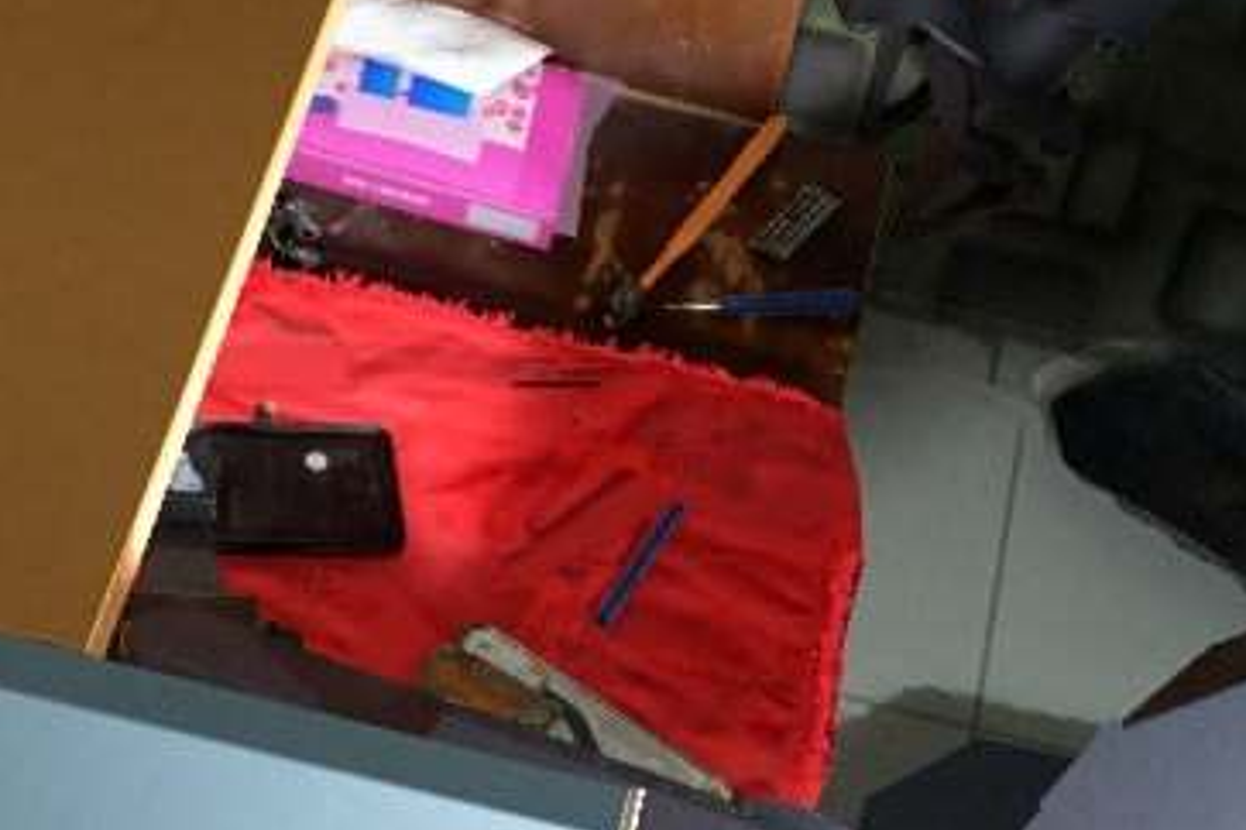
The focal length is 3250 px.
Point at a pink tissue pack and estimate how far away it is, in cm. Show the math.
Pixel: (399, 142)
Opposite edges: (425, 215), (487, 21)
Size in the image = sqrt((487 - 425)**2 + (215 - 21)**2) = 204 px
Real size ~ 11.0 cm
Depth = focal length * real size / size in the image = 3250 * 11.0 / 204 = 175.2 cm
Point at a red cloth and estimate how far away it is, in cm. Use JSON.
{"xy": [767, 677], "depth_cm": 152.7}
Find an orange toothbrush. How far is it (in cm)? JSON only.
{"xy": [708, 207], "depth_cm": 170.6}
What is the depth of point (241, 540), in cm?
151.3
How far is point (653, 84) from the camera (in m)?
1.760
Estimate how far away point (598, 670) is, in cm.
150.4
